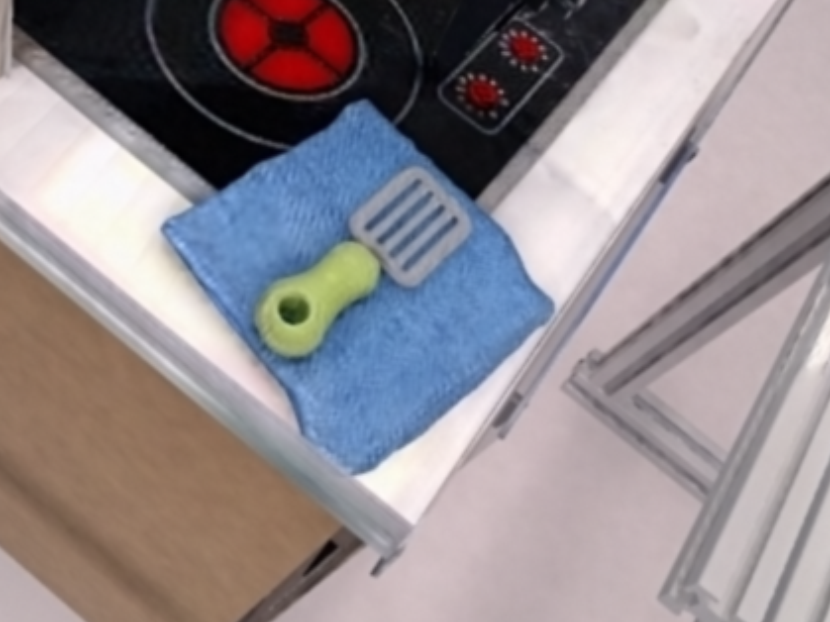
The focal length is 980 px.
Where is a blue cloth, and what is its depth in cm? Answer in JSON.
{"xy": [373, 399], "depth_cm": 31.0}
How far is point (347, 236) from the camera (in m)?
0.329
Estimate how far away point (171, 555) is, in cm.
51.0
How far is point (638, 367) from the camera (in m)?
0.919
